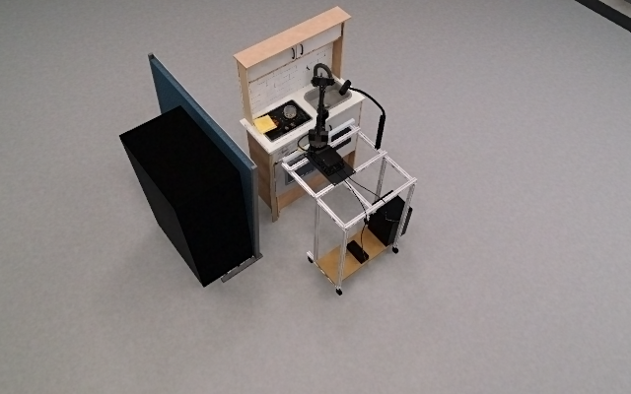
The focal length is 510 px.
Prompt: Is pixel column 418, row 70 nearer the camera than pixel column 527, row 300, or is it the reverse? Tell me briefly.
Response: Closer: pixel column 527, row 300

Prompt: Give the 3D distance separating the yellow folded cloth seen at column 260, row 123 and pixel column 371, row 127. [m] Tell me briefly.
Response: About 1.17 m.

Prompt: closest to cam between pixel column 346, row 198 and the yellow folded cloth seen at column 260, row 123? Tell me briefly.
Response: Looks like the yellow folded cloth seen at column 260, row 123.

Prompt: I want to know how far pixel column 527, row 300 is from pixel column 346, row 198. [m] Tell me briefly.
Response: Best guess: 1.23 m.

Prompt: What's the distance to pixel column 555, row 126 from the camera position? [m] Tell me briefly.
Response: It's roughly 3.70 m from the lens.

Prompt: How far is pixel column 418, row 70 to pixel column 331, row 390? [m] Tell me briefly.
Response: That's roughly 2.54 m.

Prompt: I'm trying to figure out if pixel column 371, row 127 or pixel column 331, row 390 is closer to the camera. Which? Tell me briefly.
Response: Pixel column 331, row 390 sits closer.

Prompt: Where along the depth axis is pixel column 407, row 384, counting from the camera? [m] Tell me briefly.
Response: 2.64 m.

